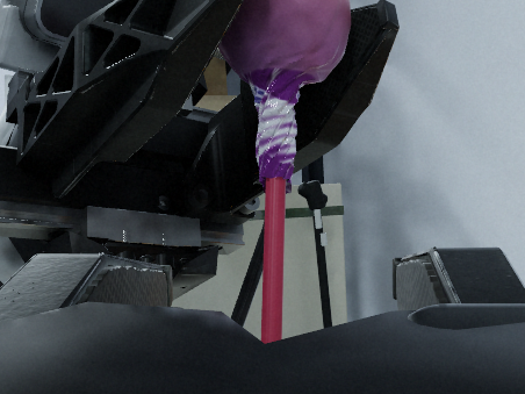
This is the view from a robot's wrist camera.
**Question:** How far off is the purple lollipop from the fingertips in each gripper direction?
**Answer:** 0.2 centimeters to the left; 3.0 centimeters up; 3.7 centimeters forward

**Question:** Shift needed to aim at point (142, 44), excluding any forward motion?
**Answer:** 2.7 centimeters to the left; 2.9 centimeters up

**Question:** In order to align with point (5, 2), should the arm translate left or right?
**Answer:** left

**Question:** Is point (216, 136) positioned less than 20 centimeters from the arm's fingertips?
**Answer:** yes

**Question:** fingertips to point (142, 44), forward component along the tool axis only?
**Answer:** 3.7 centimeters

